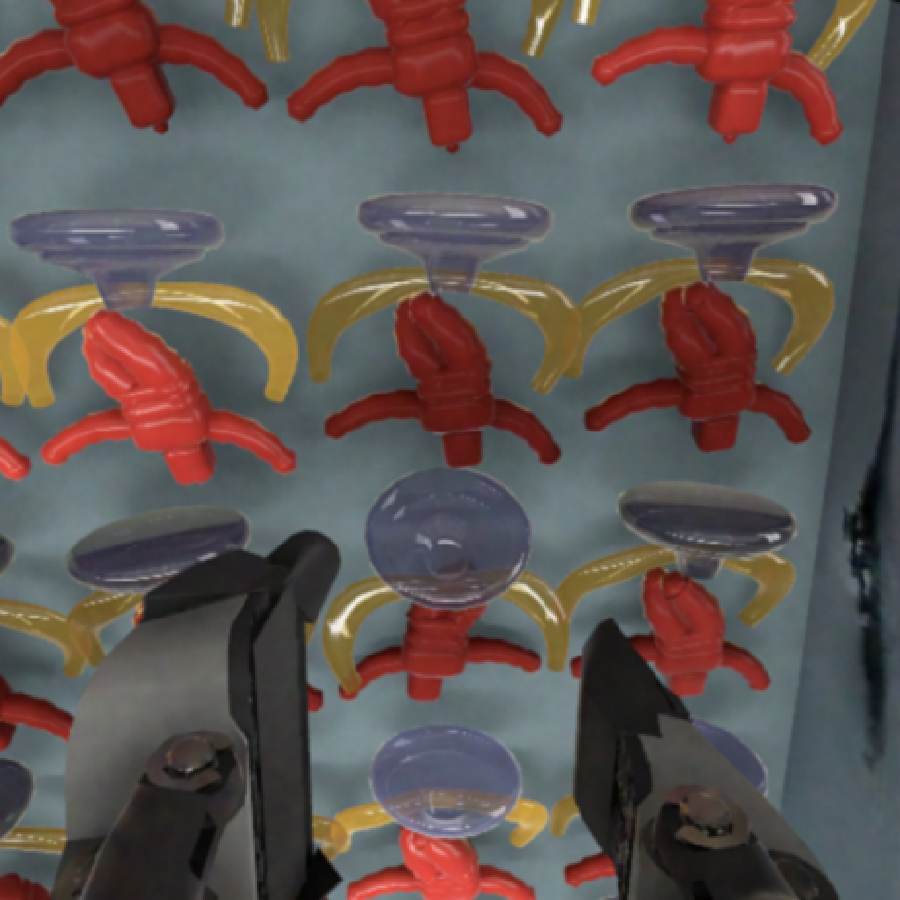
To be level with the spot at pixel <749, 8>, the gripper must still advance 3.1 centimeters.
Relative to the jaws and in their own frame, the spot at pixel <176, 429> is 5.5 centimeters to the left, 3.6 centimeters up and 2.6 centimeters forward.
In the eye-in-hand camera, the up/down gap between the gripper's aim and the spot at pixel <749, 8> is 11.5 centimeters up.
